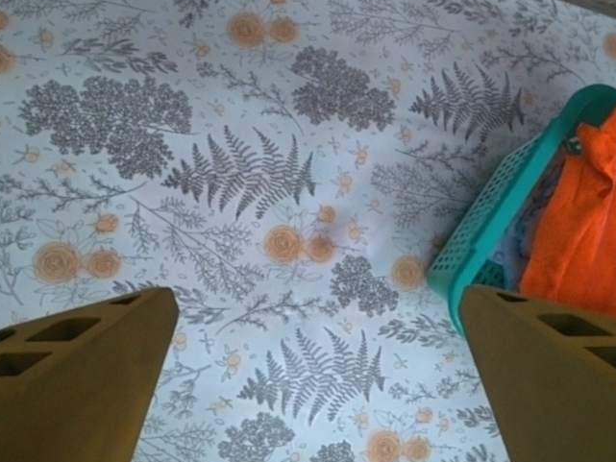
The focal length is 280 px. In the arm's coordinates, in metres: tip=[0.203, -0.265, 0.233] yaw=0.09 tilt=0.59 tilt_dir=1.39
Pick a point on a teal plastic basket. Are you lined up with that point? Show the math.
Teal plastic basket: at (591, 100)
Spot straight below the gripper: (284, 250)
Error right in the picture: about 0.269 m
Error up in the picture: about 0.133 m
Picture right, in the arm's axes = (cos(yaw), sin(yaw)) = (cos(0.09), sin(0.09)) = (0.996, 0.090)
Picture up, in the arm's axes = (-sin(yaw), cos(yaw)) = (-0.090, 0.996)
Move = error right * picture right + error up * picture up = 0.269 * (0.996, 0.090) + 0.133 * (-0.090, 0.996) = (0.256, 0.157) m
Target = tip + move = (0.203, -0.265) + (0.256, 0.157) = (0.459, -0.108) m
Distance to move = sqrt(0.256^2 + 0.157^2) = 0.300 m
Lined up (within 0.02 m)? 0.300 >= 0.02, so no
